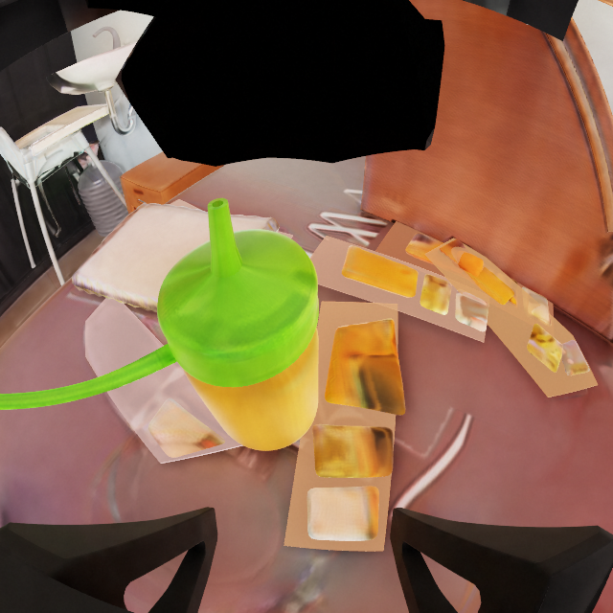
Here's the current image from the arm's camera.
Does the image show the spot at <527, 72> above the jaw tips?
yes
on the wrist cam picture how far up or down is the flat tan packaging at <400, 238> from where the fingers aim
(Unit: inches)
up 6.4
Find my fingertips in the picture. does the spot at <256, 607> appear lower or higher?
lower
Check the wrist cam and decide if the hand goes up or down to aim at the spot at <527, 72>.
up
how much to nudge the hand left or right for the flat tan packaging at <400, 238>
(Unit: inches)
right 3.7
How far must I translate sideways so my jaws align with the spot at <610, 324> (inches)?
right 11.4
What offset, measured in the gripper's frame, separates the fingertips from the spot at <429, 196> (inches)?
right 4.6, up 7.7, forward 6.4
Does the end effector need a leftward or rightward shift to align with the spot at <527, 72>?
right
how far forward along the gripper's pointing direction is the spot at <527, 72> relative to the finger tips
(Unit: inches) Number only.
1.1
